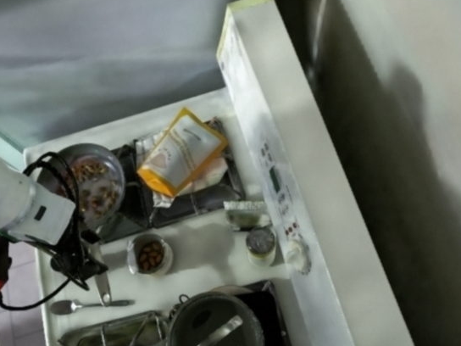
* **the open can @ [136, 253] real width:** 9.6 cm.
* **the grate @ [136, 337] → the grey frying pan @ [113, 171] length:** 36.2 cm.
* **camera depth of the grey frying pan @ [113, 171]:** 98.2 cm.
